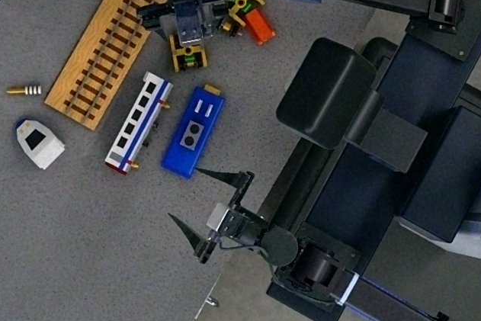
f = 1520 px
- true width of the roof (metres): 0.06
- gripper opening for the train nose (metres): 0.06
- the roof length estimate (metres): 0.17
- Euclidean distance the roof at (x=208, y=113) to the train nose at (x=41, y=152) (metres): 0.31
